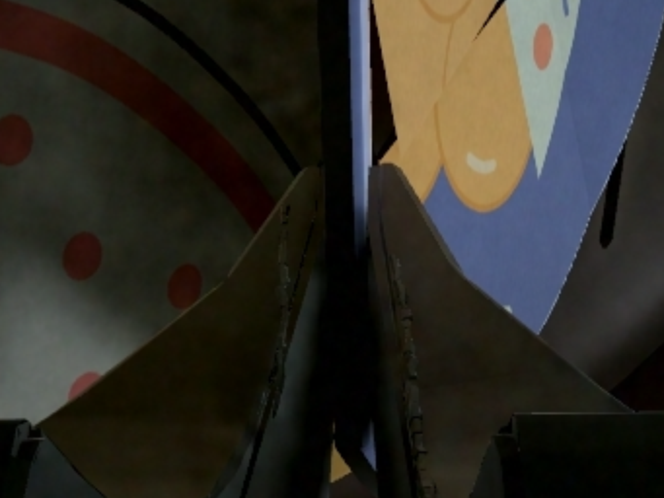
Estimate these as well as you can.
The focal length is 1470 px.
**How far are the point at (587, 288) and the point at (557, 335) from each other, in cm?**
1.1 centimetres

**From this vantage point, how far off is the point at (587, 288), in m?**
0.261 metres

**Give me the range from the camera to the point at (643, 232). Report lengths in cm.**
27.1 centimetres

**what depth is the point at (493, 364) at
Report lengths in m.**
0.093 metres

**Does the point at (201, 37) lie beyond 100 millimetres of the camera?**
Yep

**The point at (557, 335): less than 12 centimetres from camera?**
Nope

